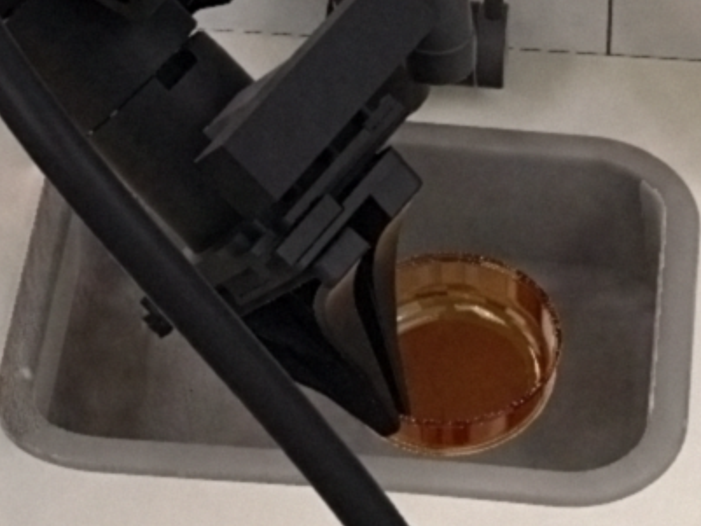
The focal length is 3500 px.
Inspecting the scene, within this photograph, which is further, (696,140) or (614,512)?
(696,140)

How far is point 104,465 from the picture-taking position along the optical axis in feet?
3.983

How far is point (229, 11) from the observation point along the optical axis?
1.363 metres

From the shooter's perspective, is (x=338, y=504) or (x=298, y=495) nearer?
(x=338, y=504)

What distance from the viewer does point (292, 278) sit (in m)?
1.171

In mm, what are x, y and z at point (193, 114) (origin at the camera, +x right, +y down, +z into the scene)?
(-53, -50, 1175)

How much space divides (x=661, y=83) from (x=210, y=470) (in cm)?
25.8

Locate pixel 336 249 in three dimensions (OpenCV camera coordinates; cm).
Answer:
(-0.5, -0.5, 116.1)

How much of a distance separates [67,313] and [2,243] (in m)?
0.049

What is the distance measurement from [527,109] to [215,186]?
24.6 centimetres

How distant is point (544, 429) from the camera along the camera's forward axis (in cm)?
130.8

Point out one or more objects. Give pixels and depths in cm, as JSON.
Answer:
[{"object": "tap lever", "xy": [493, 7], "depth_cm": 130.2}]

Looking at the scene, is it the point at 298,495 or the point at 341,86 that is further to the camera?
the point at 298,495

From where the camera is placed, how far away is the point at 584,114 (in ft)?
4.377

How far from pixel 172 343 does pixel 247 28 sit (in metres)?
0.128

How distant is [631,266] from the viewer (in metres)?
1.340

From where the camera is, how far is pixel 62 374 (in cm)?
132.1

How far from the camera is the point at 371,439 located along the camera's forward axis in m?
1.307
